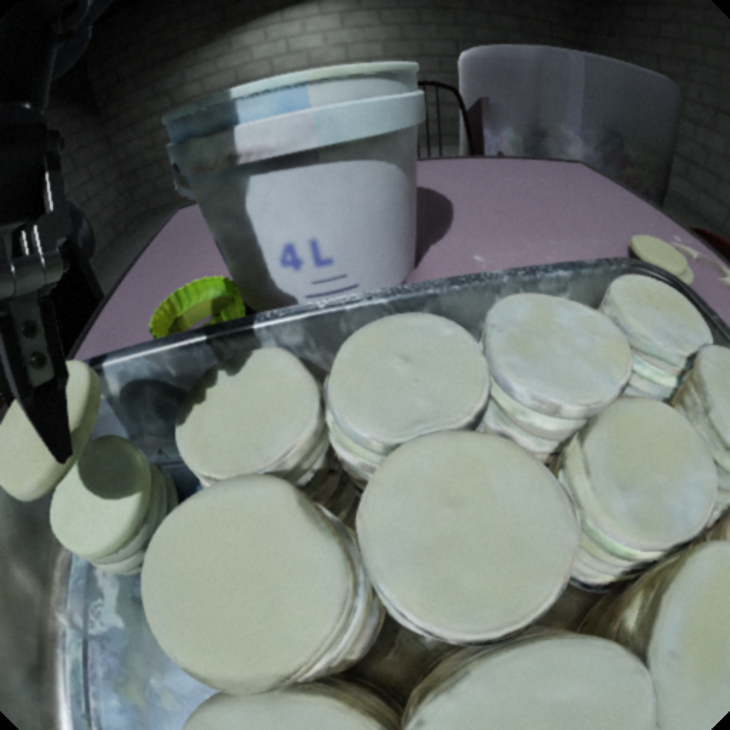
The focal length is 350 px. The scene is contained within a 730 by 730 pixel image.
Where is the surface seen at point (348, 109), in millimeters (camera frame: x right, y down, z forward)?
(-9, -137, 151)

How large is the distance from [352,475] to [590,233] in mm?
388

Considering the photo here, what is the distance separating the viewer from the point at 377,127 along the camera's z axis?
166 millimetres

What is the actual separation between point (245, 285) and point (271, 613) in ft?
0.77

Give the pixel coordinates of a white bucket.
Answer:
[304,188]

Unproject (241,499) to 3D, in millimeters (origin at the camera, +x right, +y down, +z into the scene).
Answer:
(-39, 43, 99)

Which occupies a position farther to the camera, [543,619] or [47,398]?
[543,619]

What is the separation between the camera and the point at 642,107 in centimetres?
72.4

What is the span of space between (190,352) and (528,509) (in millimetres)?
178

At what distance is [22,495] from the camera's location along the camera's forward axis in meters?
0.08

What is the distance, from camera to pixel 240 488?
102mm

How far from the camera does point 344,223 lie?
0.21m

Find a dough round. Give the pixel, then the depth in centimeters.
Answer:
(228, 435), 13.4 centimeters

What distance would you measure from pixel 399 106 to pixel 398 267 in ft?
0.42

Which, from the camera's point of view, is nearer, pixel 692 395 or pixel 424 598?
pixel 424 598

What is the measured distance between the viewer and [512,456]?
108mm

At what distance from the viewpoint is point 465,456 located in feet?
0.36

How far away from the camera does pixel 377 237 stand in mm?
230

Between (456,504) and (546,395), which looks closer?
(456,504)
